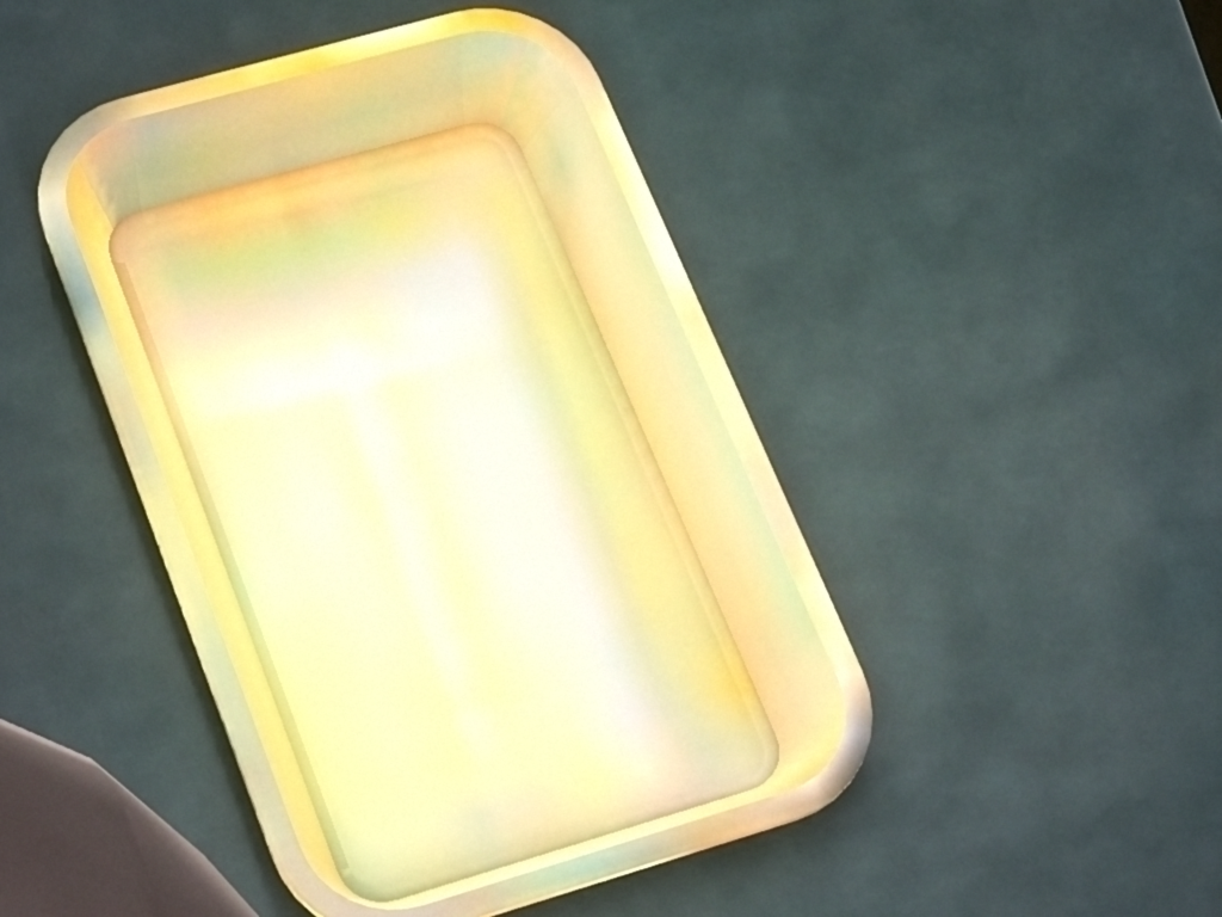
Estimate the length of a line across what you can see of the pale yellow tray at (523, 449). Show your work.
True size ≈ 12.3 cm
Opposite edges: (166, 565), (724, 361)
Size in pixels = √((724 − 166)² + (565 − 361)²) = 594 px
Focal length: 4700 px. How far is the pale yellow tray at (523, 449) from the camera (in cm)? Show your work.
Depth = focal length × true size / size in pixels = 4700 × 12.3 / 594 = 97.3 cm
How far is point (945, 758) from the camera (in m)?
0.965
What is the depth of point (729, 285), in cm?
100.4
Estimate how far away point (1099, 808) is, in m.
0.964
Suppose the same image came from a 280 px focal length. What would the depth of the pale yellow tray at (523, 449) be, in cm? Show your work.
Depth = focal length × true size / size in pixels = 280 × 12.3 / 594 = 5.8 cm
